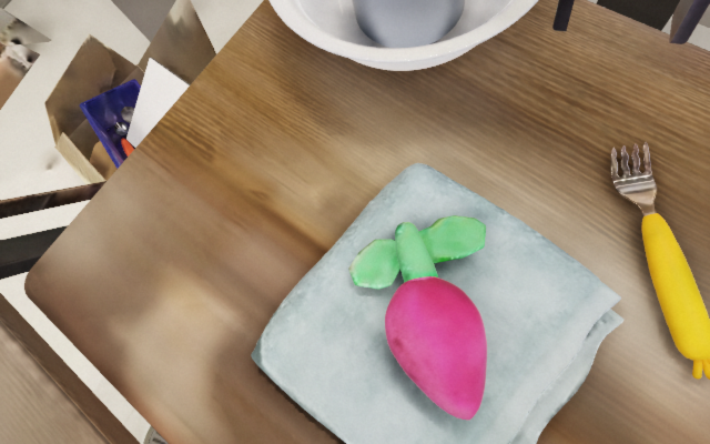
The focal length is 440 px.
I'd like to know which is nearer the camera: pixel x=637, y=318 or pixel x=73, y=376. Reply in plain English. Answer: Pixel x=73, y=376 is nearer.
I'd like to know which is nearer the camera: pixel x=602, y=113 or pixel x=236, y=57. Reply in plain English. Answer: Pixel x=602, y=113 is nearer.
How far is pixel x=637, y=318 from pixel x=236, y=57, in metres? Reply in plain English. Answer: The distance is about 0.363 metres.
